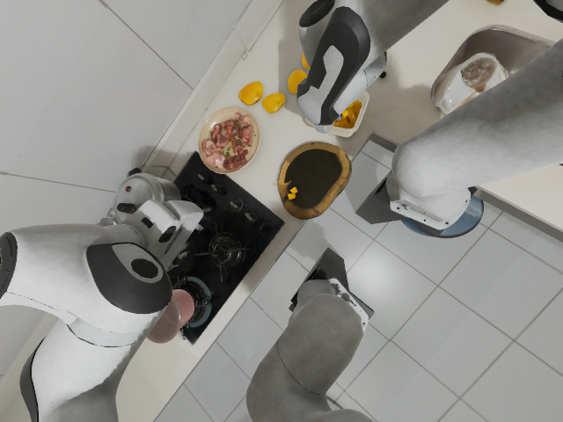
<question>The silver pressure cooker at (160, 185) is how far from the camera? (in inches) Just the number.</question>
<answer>28.2</answer>
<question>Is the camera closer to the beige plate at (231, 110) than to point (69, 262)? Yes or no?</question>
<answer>no</answer>
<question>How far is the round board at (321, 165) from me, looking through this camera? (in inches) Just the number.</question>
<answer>28.2</answer>
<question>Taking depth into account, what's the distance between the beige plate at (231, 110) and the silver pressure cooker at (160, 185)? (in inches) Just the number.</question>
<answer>14.8</answer>
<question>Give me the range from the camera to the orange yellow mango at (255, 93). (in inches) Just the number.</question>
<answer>32.3</answer>
